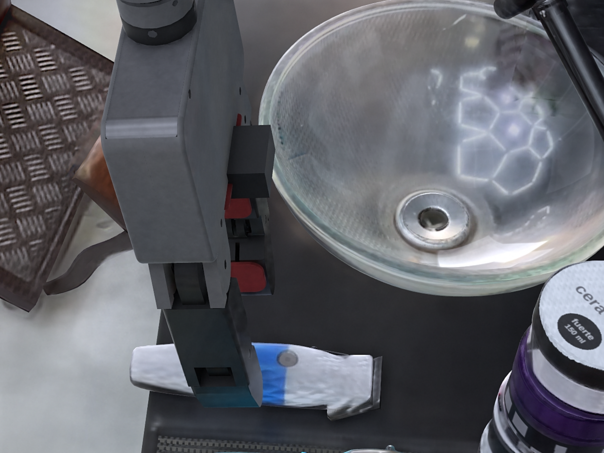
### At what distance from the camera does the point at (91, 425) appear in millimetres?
2341

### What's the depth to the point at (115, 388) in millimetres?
2386

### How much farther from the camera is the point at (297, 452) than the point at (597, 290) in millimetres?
153

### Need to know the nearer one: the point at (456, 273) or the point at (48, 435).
point at (456, 273)

